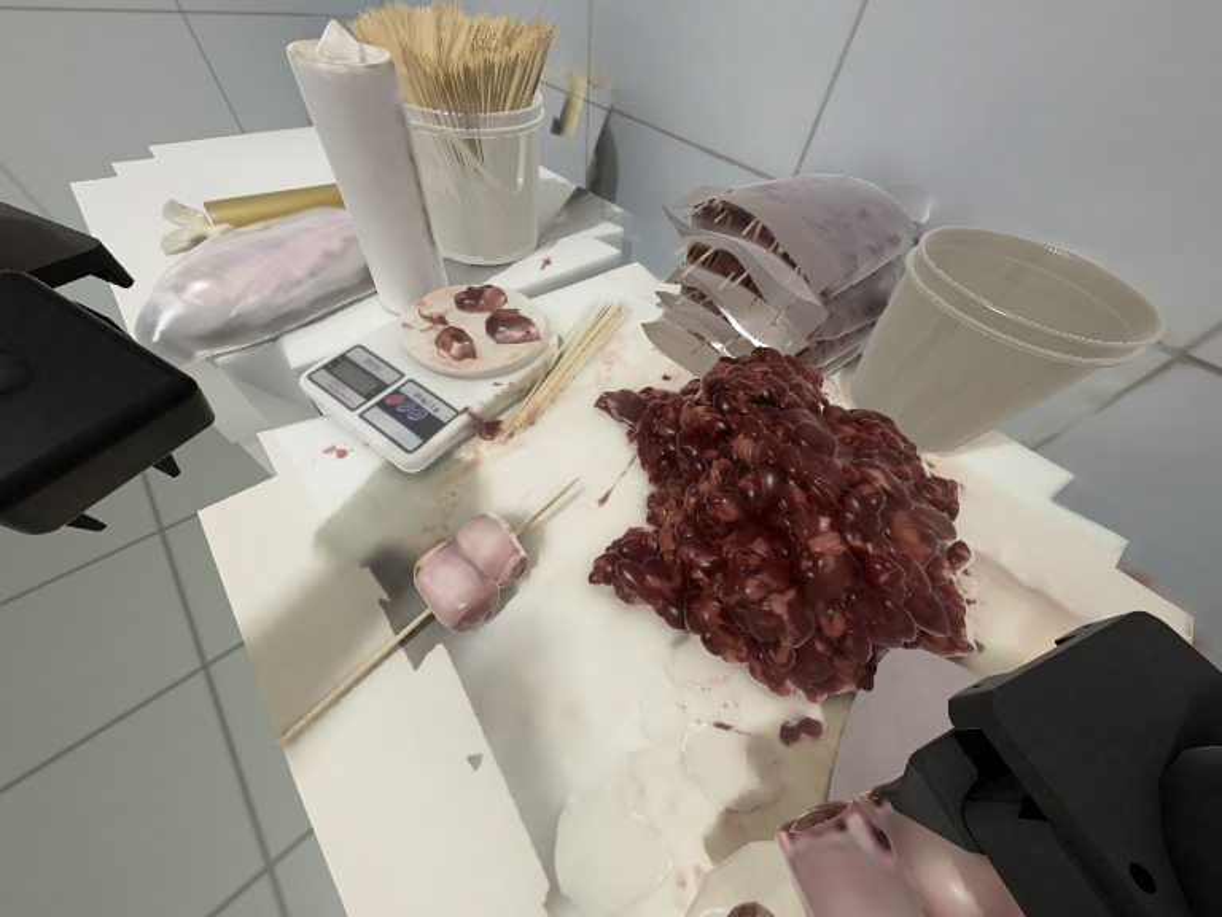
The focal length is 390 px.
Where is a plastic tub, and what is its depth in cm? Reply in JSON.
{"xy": [965, 320], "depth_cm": 31.0}
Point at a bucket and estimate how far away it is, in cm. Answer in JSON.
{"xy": [489, 196], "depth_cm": 48.1}
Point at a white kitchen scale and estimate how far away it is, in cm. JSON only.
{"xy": [385, 397], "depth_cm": 36.3}
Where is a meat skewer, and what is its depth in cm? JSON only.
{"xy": [474, 573], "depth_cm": 26.4}
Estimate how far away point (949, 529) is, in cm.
27.6
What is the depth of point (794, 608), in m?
0.243
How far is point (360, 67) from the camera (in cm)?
30.3
